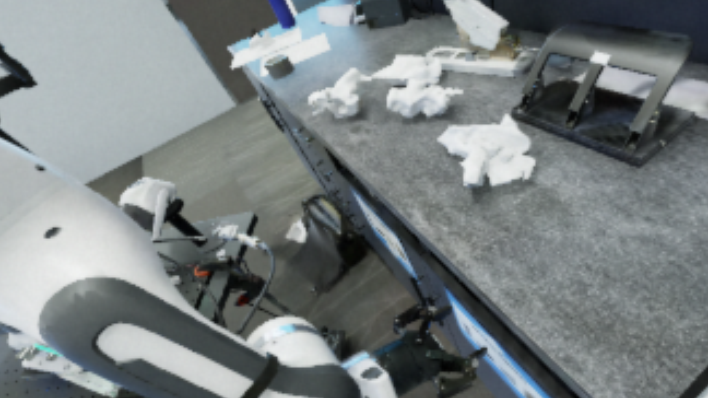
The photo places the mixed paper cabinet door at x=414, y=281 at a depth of thirty-two inches.
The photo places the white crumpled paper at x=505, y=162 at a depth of twenty-one inches.
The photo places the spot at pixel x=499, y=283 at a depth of sixteen inches.
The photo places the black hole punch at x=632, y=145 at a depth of eighteen inches.
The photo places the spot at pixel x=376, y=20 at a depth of fifty-two inches.
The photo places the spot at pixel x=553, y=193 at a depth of nineteen inches.
